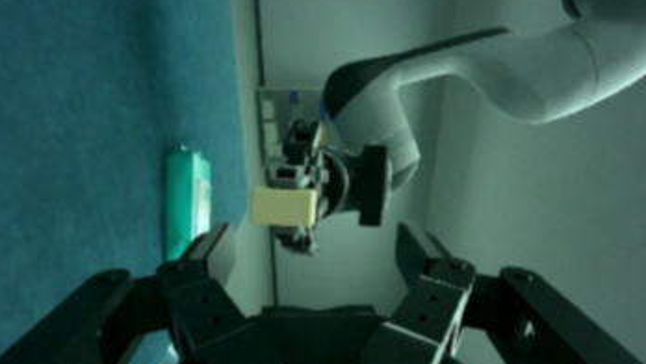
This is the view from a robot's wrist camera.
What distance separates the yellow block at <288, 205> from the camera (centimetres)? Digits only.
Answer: 20.7
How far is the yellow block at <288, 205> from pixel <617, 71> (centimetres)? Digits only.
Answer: 44.3
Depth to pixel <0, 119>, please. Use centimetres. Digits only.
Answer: 23.4
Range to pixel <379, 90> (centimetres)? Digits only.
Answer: 42.3
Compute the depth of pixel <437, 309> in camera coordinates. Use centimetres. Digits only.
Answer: 7.4
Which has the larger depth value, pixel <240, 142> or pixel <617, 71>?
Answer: pixel <240, 142>
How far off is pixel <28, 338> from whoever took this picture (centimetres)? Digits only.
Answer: 6.9
